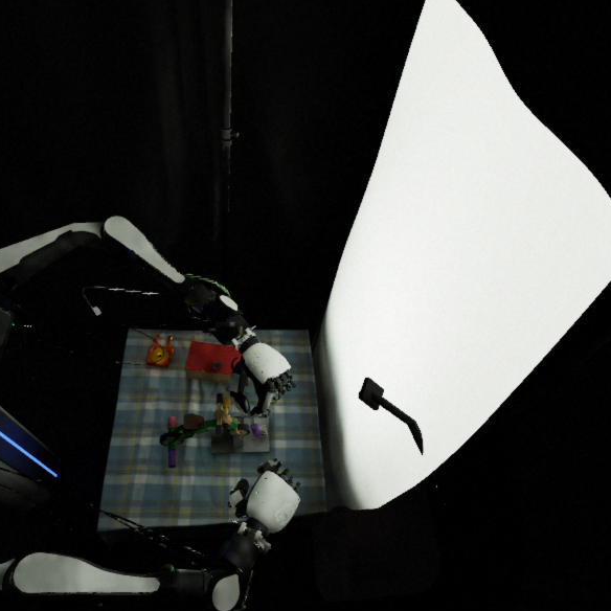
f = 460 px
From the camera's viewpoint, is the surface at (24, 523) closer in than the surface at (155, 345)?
no
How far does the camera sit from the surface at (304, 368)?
50.8 in
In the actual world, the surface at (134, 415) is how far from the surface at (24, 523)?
26.1 in
